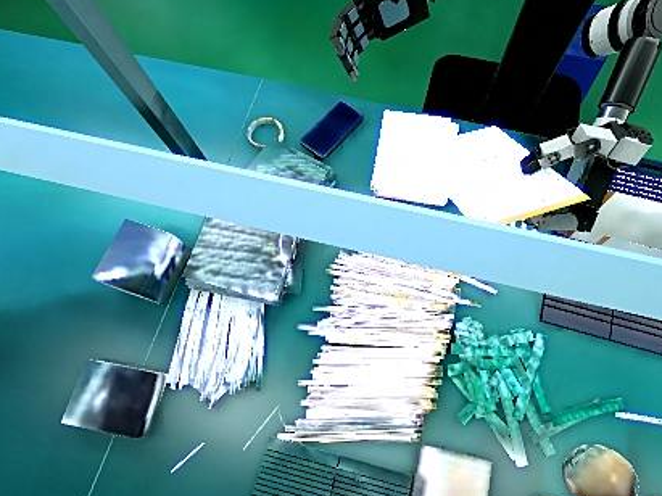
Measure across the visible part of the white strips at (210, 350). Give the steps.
Actual span ≈ 17.9 cm
Opposite edges: (177, 344), (262, 361)
Apparent span = √((262 − 177)² + (361 − 344)²) = 87 px
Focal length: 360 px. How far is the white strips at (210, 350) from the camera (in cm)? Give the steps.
Depth = focal length × actual span ÷ apparent span = 360 × 17.9 ÷ 87 = 74.1 cm
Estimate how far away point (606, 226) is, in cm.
74.5
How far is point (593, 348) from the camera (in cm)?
74.9
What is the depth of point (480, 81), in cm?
137.0
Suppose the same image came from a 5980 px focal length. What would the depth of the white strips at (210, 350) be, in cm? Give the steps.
Depth = focal length × actual span ÷ apparent span = 5980 × 17.9 ÷ 87 = 1230.4 cm
